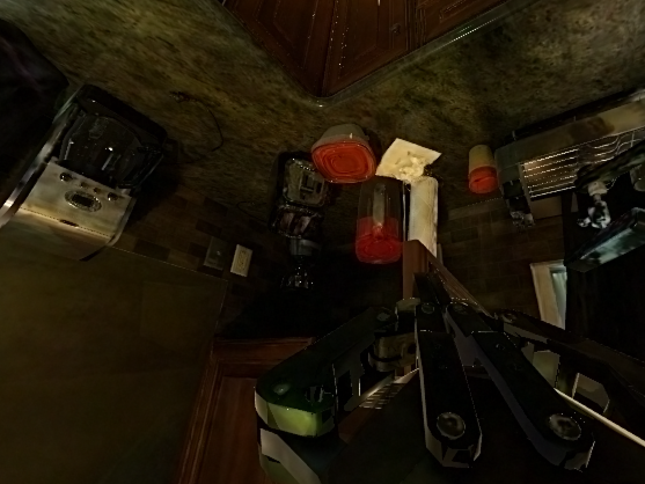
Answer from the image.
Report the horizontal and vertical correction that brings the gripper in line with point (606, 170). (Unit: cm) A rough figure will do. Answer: You'd go 31 cm right and 5 cm up.
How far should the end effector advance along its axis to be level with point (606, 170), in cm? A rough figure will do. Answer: Something like 29 cm.
